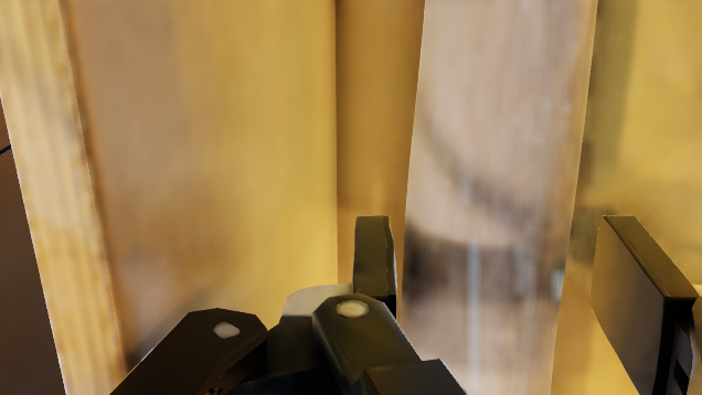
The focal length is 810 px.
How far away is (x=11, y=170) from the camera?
0.70m

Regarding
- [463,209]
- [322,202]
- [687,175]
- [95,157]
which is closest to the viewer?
[95,157]

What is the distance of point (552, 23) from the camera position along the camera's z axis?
0.415 feet

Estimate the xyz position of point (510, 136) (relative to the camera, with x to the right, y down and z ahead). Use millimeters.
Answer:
(27, -10, 134)

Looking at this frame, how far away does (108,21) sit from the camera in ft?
0.32

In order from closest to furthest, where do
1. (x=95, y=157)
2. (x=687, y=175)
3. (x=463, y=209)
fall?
(x=95, y=157) < (x=463, y=209) < (x=687, y=175)

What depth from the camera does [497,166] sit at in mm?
137

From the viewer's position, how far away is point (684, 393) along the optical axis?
0.423 ft

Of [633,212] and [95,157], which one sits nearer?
[95,157]

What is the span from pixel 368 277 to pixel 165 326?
0.115 ft

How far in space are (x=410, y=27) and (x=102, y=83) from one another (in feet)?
0.28

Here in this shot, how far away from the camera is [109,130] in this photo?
0.10 meters

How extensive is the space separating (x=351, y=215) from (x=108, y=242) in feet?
0.32

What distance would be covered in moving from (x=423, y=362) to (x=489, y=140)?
47mm

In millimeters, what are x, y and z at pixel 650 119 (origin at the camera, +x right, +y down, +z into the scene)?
(60, -16, 162)

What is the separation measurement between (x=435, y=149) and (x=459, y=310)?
0.03 meters

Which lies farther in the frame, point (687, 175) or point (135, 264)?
point (687, 175)

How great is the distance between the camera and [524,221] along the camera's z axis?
14.2 cm

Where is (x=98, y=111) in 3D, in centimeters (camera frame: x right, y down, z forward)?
(-3.1, -1.1, 10.0)

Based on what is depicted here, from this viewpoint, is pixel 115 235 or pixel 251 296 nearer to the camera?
pixel 115 235

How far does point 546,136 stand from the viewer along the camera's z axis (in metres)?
0.14

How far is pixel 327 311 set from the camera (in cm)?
12.2

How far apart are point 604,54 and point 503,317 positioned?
0.182 feet
